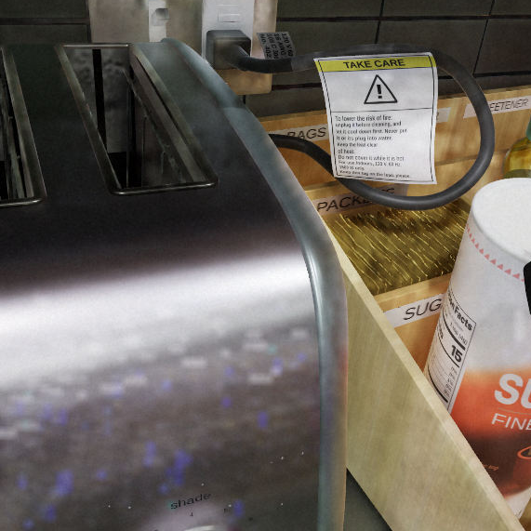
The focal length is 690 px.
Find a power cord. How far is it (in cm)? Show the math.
Pixel: (392, 98)
Edges: (356, 195), (372, 43)
Size in the image = sqrt((372 - 356)^2 + (195 - 43)^2) = 153 px
Real size ≈ 8.4 cm
Distance from the camera = focal length * real size / size in the image = 690 * 8.4 / 153 = 37.9 cm
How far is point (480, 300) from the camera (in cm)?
29.7
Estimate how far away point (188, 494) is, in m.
0.224
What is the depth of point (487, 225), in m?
0.288
